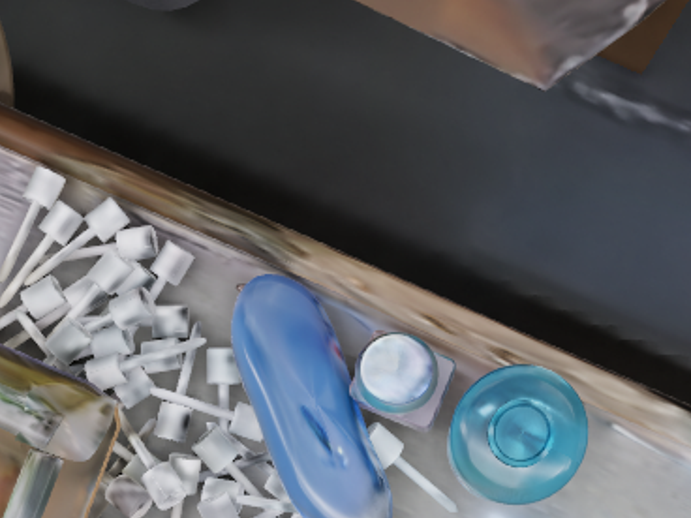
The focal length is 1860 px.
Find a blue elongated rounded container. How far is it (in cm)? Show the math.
Position in the image: (350, 500)
Opposite edges: (261, 433), (354, 400)
Span in pixels = √((354 - 261)² + (433 - 400)²) = 99 px
Physical span ≈ 5.8 cm
Depth = focal length · physical span / span in pixels = 1860 · 5.8 / 99 = 109.0 cm
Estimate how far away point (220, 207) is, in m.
1.140
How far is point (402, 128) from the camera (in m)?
1.857
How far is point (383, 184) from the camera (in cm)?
185.2
